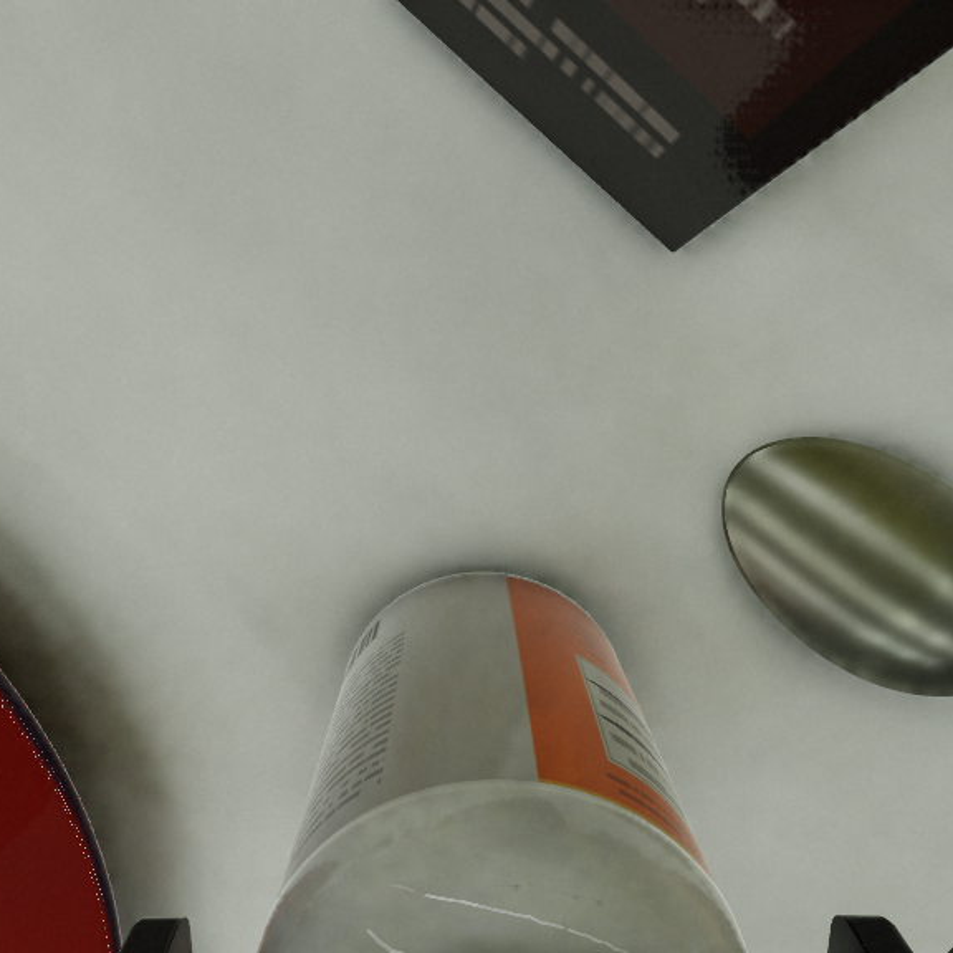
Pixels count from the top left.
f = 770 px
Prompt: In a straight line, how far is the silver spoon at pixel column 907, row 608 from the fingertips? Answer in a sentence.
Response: The straight-line distance between the gripper tips and the silver spoon is 95 mm.

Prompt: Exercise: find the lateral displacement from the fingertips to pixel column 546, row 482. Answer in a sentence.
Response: In the left-right direction, pixel column 546, row 482 is displaced from the claw by 12 mm to the right.

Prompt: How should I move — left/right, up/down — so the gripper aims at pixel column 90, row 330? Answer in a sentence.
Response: To point right at pixel column 90, row 330, I need to shift 82 mm to the left and 83 mm up.

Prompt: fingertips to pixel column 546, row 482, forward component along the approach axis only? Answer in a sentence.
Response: For the fingertips to be even with pixel column 546, row 482, the arm must advance 59 mm.

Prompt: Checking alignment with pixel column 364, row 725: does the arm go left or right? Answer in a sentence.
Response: To grasp pixel column 364, row 725, the jaws have to slide left.

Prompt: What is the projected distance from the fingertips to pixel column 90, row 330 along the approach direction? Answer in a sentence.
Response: In the pointing direction, the distance still to close between the jaws and pixel column 90, row 330 is 60 mm.

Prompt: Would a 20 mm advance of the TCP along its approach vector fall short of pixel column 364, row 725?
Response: no

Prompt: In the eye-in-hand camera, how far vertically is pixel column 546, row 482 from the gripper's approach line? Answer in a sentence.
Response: Looking through the wrist camera, the vertical separation between the gripper's forward line and pixel column 546, row 482 is 51 mm up.

